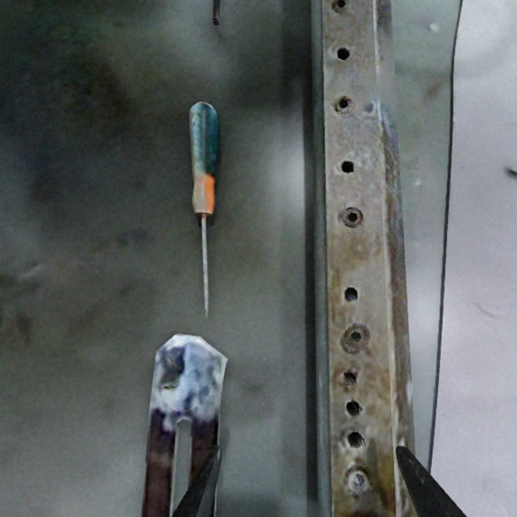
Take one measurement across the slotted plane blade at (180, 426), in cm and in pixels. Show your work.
Real span ~ 4.3 cm
Endpoints: (148, 423), (218, 431)
Span in pixels = sqrt((218 - 148)**2 + (431 - 423)**2) = 70 px
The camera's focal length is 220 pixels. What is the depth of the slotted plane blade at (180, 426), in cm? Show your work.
Depth = focal length * real span / span in pixels = 220 * 4.3 / 70 = 13.5 cm
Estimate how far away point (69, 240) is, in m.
0.15
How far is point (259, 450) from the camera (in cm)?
13.5
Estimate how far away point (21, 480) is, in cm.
13.3
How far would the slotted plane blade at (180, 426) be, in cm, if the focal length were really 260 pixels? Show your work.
Depth = focal length * real span / span in pixels = 260 * 4.3 / 70 = 16.0 cm
